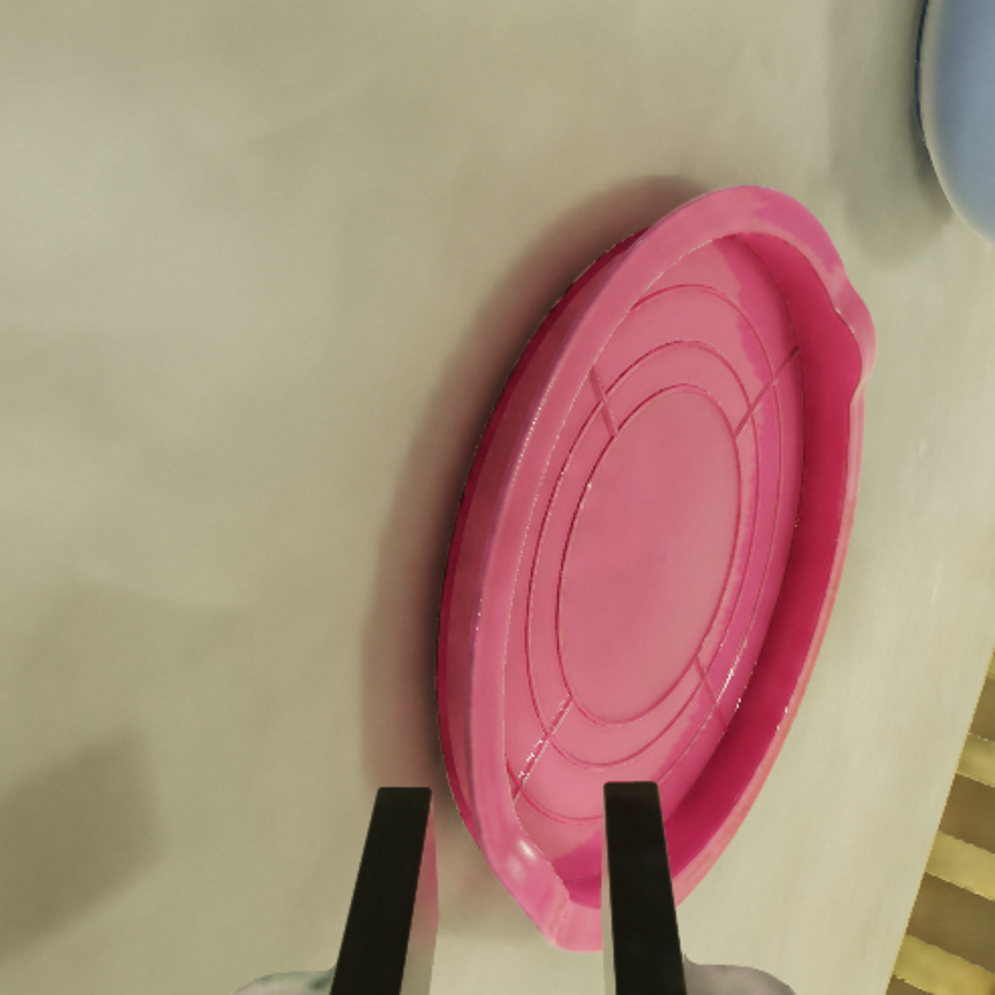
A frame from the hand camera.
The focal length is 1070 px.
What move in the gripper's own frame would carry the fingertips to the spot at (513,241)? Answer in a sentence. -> The fingertips need to go 0.1 inches left, 2.6 inches up and 3.1 inches forward.
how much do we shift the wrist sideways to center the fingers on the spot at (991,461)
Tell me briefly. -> 8.5 inches right, approximately.
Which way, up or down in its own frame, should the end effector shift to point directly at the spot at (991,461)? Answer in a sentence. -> For pointing at the spot at (991,461), the required vertical shift in the gripper's own frame is down.
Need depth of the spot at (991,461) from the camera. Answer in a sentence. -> I'd estimate 20.6 inches.
